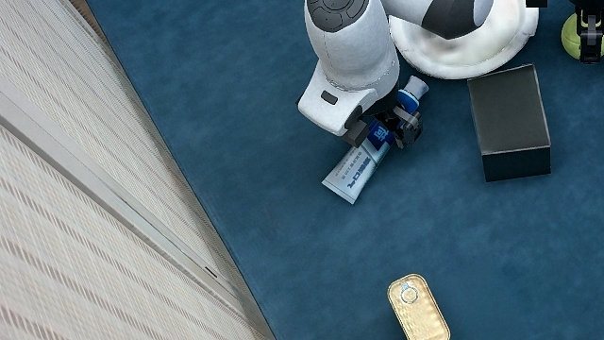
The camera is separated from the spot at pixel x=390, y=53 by 125 cm.
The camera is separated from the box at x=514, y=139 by 135 cm.
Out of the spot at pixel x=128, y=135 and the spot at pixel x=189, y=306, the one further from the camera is the spot at pixel x=128, y=135.
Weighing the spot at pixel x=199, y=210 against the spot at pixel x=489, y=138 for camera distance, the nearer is the spot at pixel x=489, y=138.
